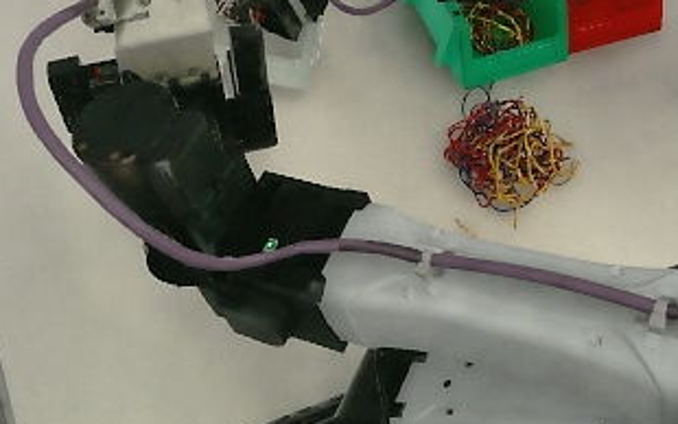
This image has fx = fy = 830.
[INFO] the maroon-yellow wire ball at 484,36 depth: 35.2 inches.
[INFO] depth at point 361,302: 15.6 inches.
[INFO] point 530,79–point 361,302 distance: 21.9 inches.
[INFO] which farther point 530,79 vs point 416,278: Point 530,79.
